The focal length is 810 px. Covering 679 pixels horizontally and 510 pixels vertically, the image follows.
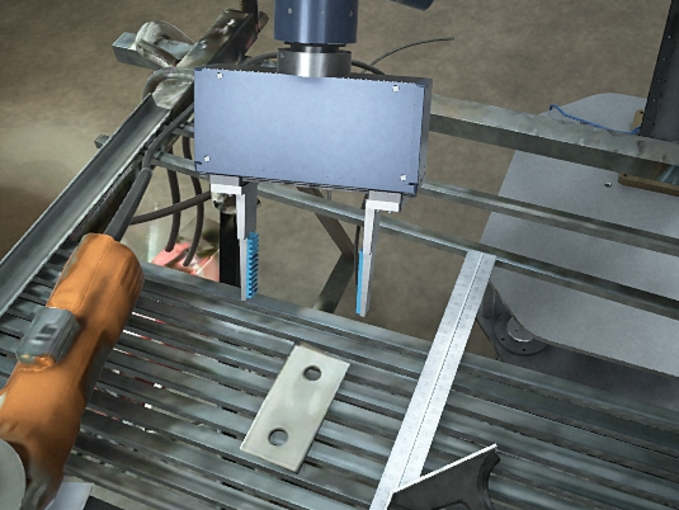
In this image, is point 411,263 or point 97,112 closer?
point 411,263

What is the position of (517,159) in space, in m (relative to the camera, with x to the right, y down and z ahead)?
(0.319, -0.172, 1.450)

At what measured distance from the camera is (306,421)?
0.62 metres

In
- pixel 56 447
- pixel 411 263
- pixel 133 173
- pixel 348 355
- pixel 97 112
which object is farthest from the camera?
pixel 97 112

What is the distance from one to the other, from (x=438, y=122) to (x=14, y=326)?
49.6 centimetres

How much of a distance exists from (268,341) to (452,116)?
37.4 centimetres

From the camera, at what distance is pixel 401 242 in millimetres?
1875

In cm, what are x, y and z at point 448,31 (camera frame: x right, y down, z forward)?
(32.5, -66.7, 238.6)

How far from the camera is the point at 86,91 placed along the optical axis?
2.34 metres

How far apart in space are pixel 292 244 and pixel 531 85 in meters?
0.82

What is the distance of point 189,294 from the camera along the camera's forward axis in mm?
710

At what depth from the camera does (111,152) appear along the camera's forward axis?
0.82m

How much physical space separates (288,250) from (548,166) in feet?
2.25

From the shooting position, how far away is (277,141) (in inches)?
21.75

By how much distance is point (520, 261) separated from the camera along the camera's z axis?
70.5 cm

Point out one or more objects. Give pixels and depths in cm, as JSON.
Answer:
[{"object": "frame bar", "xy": [231, 27], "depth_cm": 98.3}]

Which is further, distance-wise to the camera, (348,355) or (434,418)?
(348,355)

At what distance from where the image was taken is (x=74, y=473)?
61.4 cm
